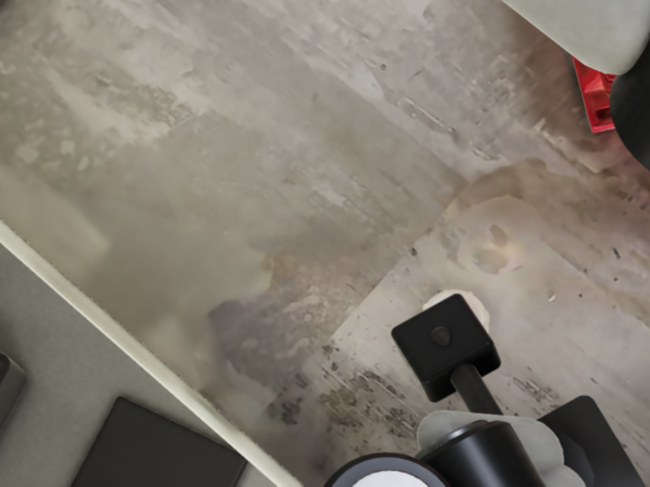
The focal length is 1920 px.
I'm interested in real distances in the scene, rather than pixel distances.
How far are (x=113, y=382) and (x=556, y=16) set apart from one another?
1.31 meters

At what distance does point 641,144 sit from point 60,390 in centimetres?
133.2

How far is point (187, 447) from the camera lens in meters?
1.91

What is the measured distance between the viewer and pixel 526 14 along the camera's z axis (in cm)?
68.9

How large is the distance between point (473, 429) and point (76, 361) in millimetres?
1153

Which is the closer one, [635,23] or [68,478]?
[635,23]

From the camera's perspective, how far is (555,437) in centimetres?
89.8

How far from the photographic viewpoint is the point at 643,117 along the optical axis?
673mm

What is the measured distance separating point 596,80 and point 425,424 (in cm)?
32.1

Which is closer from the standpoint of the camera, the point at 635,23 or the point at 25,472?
the point at 635,23

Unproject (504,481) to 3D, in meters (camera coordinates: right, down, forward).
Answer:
(0.078, 0.103, 0.831)

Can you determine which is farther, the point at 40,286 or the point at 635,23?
the point at 40,286

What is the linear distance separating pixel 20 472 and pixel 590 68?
982 mm

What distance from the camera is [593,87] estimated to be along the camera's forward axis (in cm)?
110.9

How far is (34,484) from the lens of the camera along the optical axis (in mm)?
1917

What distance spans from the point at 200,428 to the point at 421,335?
3.194ft

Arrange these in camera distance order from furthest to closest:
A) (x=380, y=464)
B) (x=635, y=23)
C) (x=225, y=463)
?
1. (x=225, y=463)
2. (x=380, y=464)
3. (x=635, y=23)

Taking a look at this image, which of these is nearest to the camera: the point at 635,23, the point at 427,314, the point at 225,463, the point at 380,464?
the point at 635,23

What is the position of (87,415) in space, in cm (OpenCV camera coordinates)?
(-23.9, 17.3, 193.2)

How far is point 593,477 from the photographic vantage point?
906 millimetres

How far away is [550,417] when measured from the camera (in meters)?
0.96

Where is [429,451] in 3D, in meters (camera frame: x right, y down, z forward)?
(0.046, 0.092, 0.846)

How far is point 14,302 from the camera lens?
6.473ft
